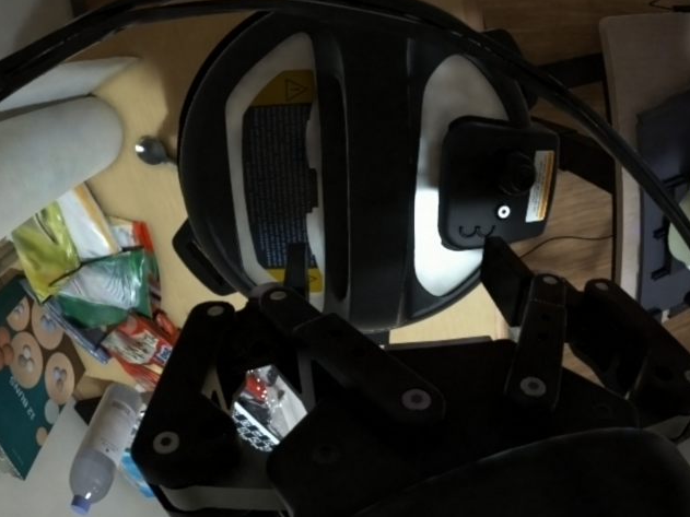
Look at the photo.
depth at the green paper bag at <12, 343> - 46.3 centimetres.
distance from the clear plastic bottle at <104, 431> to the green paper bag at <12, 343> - 21.7 centimetres.
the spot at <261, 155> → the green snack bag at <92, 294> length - 44.9 centimetres.
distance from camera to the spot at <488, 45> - 10.5 centimetres.
